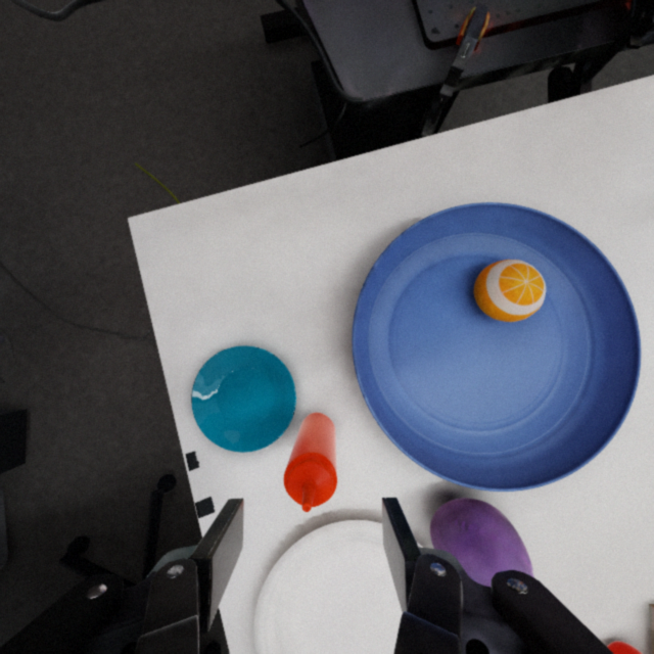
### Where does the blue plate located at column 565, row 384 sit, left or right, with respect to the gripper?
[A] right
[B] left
A

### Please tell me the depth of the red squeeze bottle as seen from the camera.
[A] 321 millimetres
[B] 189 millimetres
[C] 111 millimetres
B

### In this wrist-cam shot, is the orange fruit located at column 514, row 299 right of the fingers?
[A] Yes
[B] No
A

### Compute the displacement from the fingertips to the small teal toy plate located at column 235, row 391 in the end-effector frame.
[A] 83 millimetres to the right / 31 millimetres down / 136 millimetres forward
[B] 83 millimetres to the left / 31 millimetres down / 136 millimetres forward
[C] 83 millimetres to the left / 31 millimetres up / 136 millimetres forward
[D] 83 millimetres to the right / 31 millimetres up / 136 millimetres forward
C

